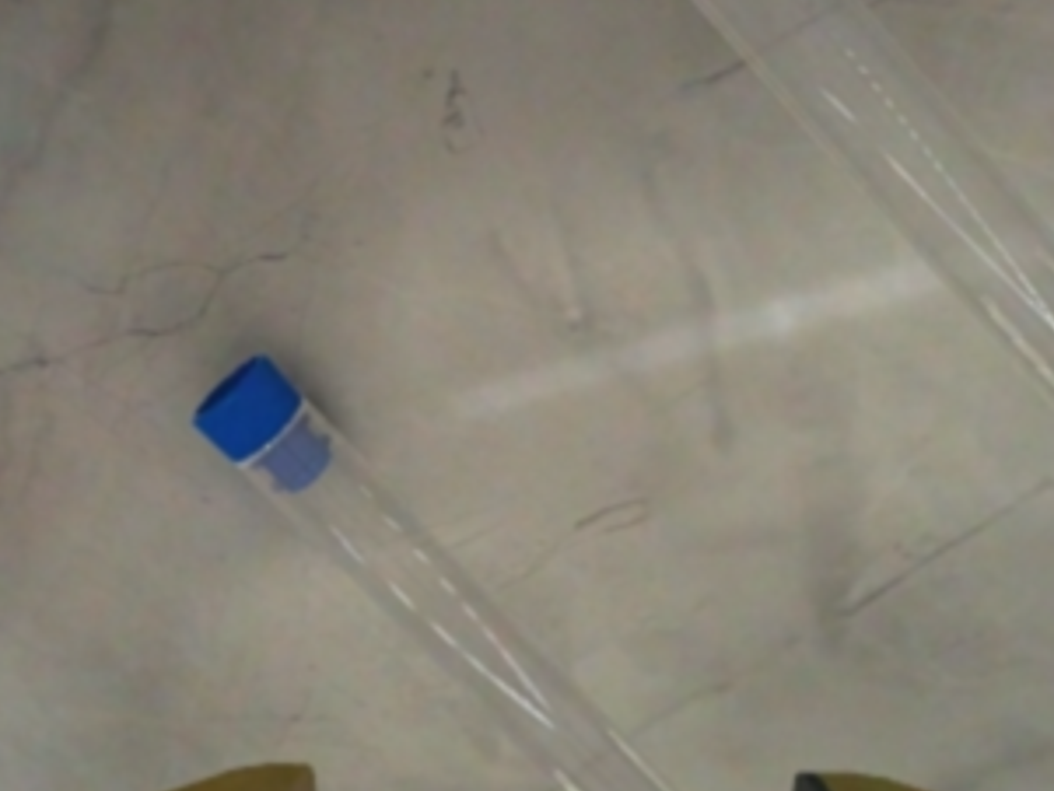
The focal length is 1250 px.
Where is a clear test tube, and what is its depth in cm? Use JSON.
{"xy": [369, 540], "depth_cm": 20.0}
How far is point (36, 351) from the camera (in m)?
0.213
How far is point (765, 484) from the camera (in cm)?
19.8
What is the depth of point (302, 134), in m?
0.185
